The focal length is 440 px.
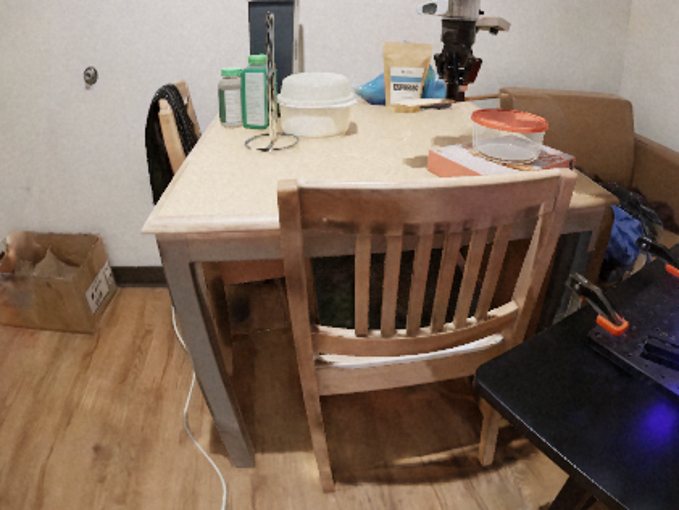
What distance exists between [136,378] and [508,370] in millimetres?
1329

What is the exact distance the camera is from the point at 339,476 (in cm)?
110.1

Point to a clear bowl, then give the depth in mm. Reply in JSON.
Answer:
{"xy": [521, 147], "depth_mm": 745}

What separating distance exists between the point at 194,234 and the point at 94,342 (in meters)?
1.131

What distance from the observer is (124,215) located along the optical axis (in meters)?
1.657

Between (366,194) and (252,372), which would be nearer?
(366,194)

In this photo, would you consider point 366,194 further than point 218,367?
No

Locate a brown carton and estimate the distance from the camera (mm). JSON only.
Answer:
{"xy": [73, 297], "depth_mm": 1452}

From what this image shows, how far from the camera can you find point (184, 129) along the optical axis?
1.174 metres

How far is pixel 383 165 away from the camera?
903 mm

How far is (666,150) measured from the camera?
1255mm

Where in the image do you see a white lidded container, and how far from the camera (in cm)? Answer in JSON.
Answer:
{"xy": [331, 117], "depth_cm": 103.4}

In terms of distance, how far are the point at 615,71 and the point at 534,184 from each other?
1.436 metres

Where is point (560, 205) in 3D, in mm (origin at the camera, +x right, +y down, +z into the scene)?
(356, -72, 638)

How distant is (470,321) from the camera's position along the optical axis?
30.95 inches

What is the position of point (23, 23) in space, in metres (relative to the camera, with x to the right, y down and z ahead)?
(-1.264, -0.763, 1.201)

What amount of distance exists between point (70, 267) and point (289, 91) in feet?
4.076

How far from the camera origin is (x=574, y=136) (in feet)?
4.499

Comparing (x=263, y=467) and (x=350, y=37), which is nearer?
(x=263, y=467)

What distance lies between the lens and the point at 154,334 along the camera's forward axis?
1576mm

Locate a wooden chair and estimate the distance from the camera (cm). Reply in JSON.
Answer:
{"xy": [412, 297], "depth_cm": 71.0}
